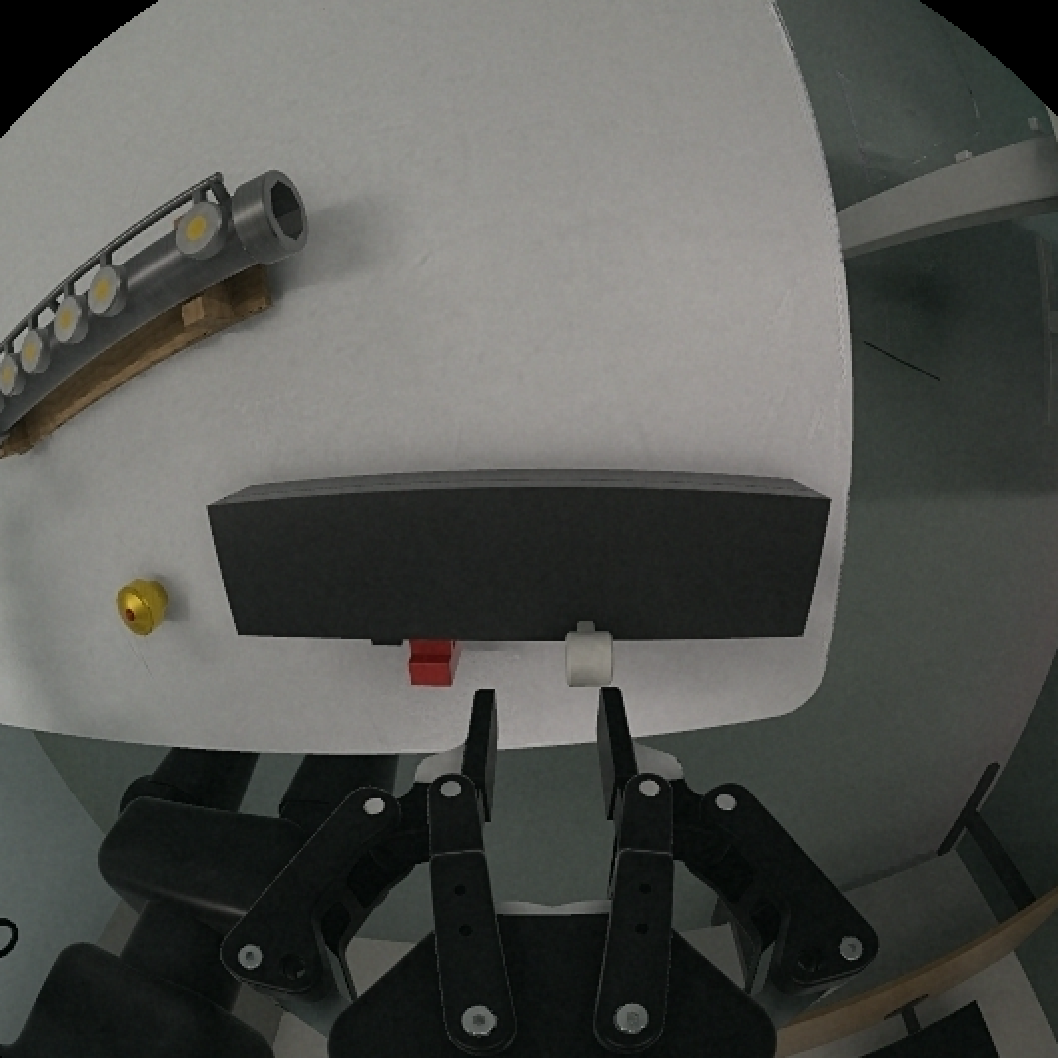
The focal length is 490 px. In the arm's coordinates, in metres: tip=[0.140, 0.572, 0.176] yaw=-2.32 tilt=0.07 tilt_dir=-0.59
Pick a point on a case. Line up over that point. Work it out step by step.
Case: pixel (561, 545)
Going straight down, the gripper lands at: (546, 600)
Gap right in the picture ≈ 0.006 m
Gap up in the picture ≈ 0.039 m
Picture right, in the arm's axes = (cos(yaw), sin(yaw)) = (cos(-2.32), sin(-2.32)) = (-0.681, -0.732)
Picture up, in the arm's axes = (-sin(yaw), cos(yaw)) = (0.732, -0.681)
Move = gap right × picture right + gap up × picture up = 0.006 × (-0.681, -0.732) + 0.039 × (0.732, -0.681) = (0.024, -0.031) m
Target = tip + move = (0.140, 0.572) + (0.024, -0.031) = (0.164, 0.541) m
Length of the move = √(0.024² + (-0.031)²) = 0.039 m
Lined up before the move (within 0.02 m)? 0.039 ≥ 0.02, so no
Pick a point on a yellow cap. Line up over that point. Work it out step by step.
Yellow cap: pixel (134, 611)
Going straight down, the gripper lands at: (546, 600)
Gap right in the picture ≈ -0.226 m
Gap up in the picture ≈ 0.005 m (measured parallel to the ground, though from here the point appears below the landing spot)
Picture right, in the arm's axes = (cos(yaw), sin(yaw)) = (cos(-2.32), sin(-2.32)) = (-0.681, -0.732)
Picture up, in the arm's axes = (-sin(yaw), cos(yaw)) = (0.732, -0.681)
Move = gap right × picture right + gap up × picture up = -0.226 × (-0.681, -0.732) + 0.005 × (0.732, -0.681) = (0.158, 0.162) m
Target = tip + move = (0.140, 0.572) + (0.158, 0.162) = (0.298, 0.734) m
Length of the move = √(0.158² + 0.162²) = 0.226 m
Lined up before the move (within 0.02 m)? 0.226 ≥ 0.02, so no
